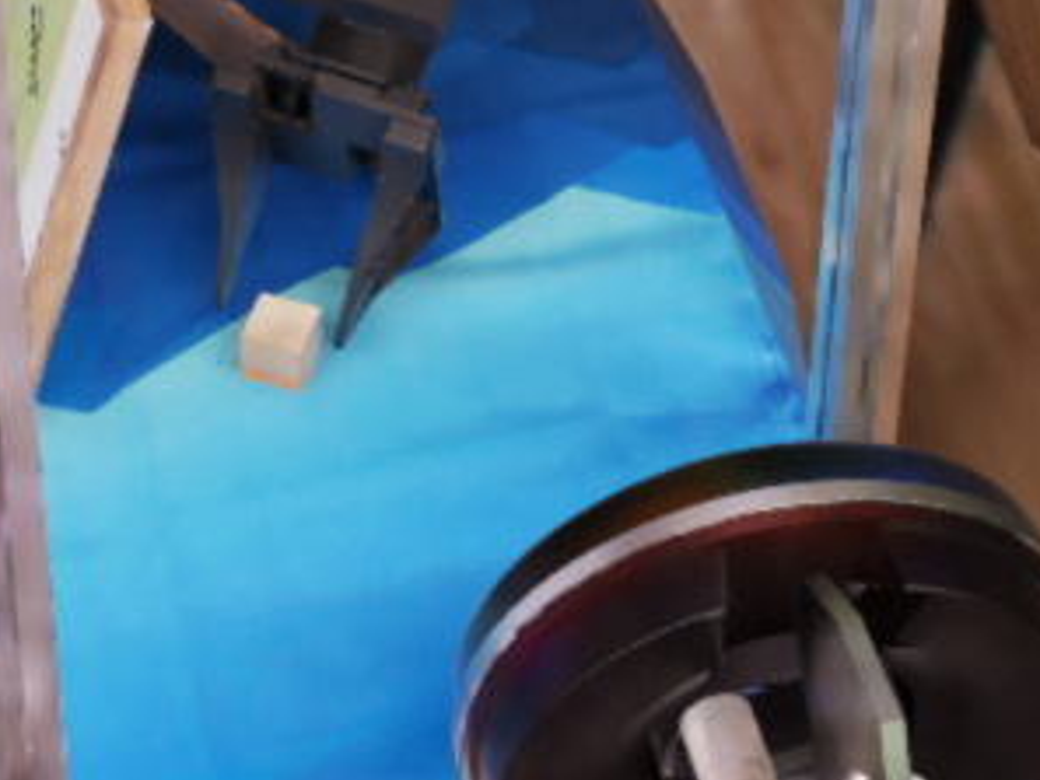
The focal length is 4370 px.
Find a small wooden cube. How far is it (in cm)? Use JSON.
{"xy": [295, 337], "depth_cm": 199.7}
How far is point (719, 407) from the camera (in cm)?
200.4
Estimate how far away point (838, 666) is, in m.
1.59
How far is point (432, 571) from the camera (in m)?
1.94
